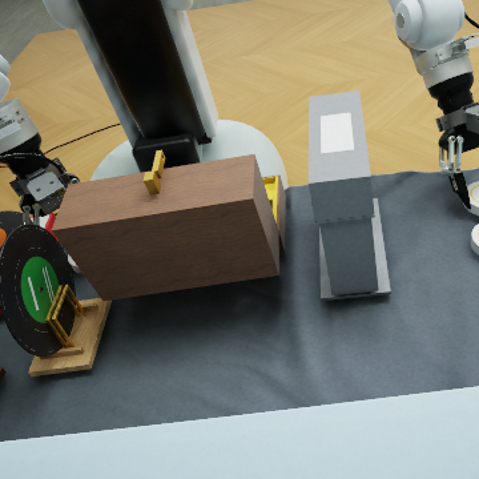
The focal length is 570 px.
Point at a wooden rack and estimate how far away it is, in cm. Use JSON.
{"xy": [87, 349], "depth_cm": 78.1}
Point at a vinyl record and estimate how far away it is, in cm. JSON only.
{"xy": [17, 281], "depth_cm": 70.3}
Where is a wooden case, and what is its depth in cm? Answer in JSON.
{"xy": [93, 221], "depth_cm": 69.4}
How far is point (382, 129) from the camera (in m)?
1.87
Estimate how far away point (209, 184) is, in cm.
70.7
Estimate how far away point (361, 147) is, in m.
0.69
